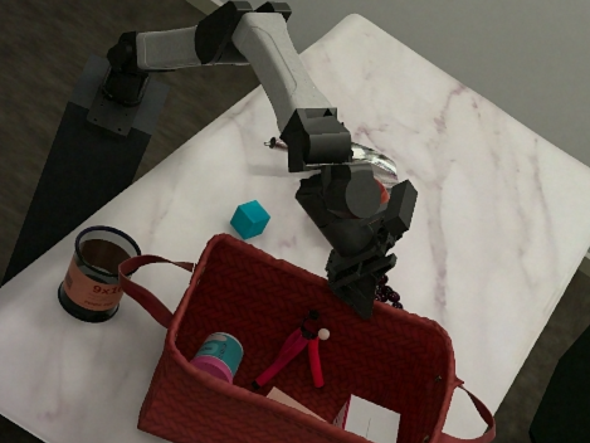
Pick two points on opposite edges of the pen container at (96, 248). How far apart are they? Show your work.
Actual size ≈ 13.2 cm
Opposite edges: (77, 318), (116, 229)
Size in the image = √((116 - 77)² + (318 - 229)²) = 97 px
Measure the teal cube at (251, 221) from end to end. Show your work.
Actual size ≈ 6.0 cm
Opposite edges: (237, 205), (261, 233)
Size in the image = √((261 - 237)² + (233 - 205)²) = 37 px
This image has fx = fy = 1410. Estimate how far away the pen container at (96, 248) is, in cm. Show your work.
Depth = focal length × actual size / size in the image = 1410 × 13.2 / 97 = 191.9 cm
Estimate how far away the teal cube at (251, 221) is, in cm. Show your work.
Depth = focal length × actual size / size in the image = 1410 × 6.0 / 37 = 228.6 cm
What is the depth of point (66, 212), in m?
2.374
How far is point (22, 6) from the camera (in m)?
3.509
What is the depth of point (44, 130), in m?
3.235
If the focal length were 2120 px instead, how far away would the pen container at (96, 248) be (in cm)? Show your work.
Depth = focal length × actual size / size in the image = 2120 × 13.2 / 97 = 288.5 cm
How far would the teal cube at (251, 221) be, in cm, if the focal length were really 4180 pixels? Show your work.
Depth = focal length × actual size / size in the image = 4180 × 6.0 / 37 = 677.8 cm
